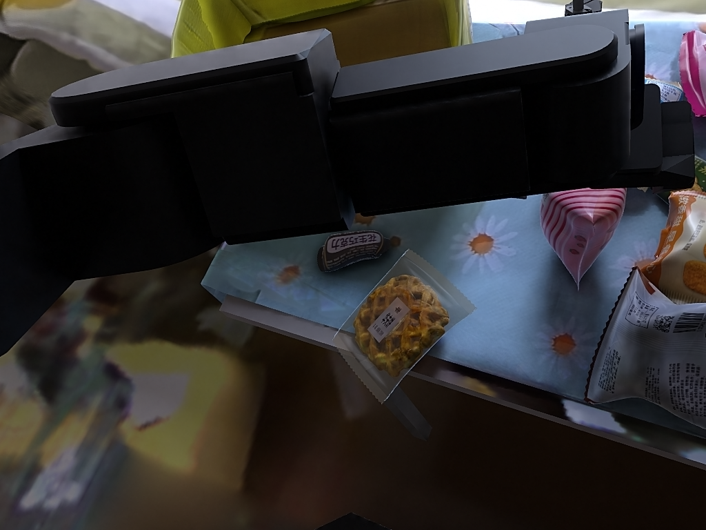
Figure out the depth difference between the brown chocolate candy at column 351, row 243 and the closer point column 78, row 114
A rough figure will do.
33 centimeters
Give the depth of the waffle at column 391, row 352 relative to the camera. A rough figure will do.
64 centimeters
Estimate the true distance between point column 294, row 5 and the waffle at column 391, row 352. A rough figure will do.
49 centimeters
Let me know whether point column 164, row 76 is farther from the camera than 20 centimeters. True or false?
true
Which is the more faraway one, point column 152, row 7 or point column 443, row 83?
point column 152, row 7
